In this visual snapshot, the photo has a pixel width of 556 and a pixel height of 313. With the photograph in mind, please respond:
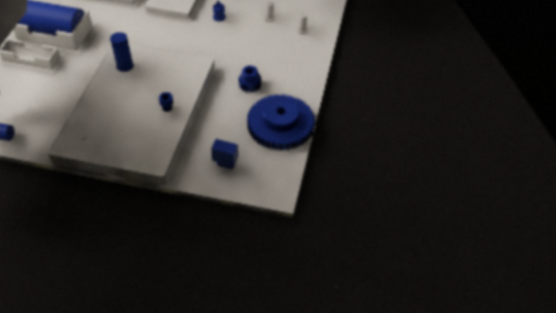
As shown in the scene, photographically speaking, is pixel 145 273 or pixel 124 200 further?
pixel 124 200

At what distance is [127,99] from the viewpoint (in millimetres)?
585

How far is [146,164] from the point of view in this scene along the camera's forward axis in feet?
1.767

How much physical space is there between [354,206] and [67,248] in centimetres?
23.9

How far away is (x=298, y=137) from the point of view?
56.5 centimetres

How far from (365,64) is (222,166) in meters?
0.200

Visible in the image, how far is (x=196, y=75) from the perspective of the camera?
23.85 inches

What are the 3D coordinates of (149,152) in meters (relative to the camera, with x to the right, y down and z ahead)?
(-0.111, -0.003, 0.547)

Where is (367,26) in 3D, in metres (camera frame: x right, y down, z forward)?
(0.099, -0.145, 0.687)

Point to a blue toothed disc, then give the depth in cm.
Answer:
[270,124], 56.5 cm

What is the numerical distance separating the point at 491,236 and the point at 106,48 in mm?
417

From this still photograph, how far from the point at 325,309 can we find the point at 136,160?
8.03 inches

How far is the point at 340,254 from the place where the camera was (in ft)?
1.679

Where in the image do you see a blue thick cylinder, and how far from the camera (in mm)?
[49,20], 629 mm

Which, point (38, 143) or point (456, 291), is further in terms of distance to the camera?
point (38, 143)

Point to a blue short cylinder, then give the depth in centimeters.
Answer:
(119, 48), 58.4 centimeters

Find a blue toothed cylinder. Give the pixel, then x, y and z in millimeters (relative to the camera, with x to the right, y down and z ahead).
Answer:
[252,75], at (-24, -78, 598)

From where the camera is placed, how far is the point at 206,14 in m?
0.683

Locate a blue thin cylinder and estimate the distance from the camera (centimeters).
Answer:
[5, 133], 55.8 centimeters

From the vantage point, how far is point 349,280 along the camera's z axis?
497mm

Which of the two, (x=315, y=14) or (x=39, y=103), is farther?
(x=315, y=14)

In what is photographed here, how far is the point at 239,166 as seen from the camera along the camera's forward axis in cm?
55.6
